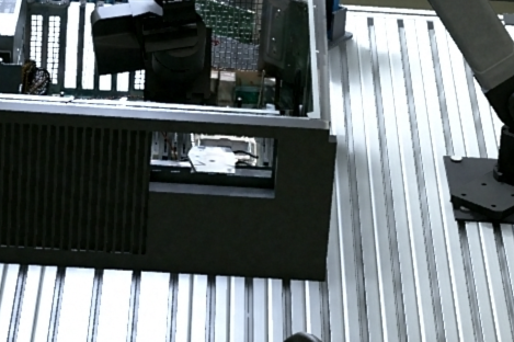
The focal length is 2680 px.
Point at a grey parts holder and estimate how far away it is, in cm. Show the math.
Position in the image: (340, 21)
Opposite edges: (338, 45), (346, 6)
Size in the image = √((346 − 338)² + (45 − 6)²) = 40 px
Actual size ≈ 5.1 cm
Distance from the camera = focal length × actual size / size in the image = 2680 × 5.1 / 40 = 341.7 cm
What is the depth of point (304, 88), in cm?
314.0
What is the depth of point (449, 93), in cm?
328.8
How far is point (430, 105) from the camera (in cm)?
324.7
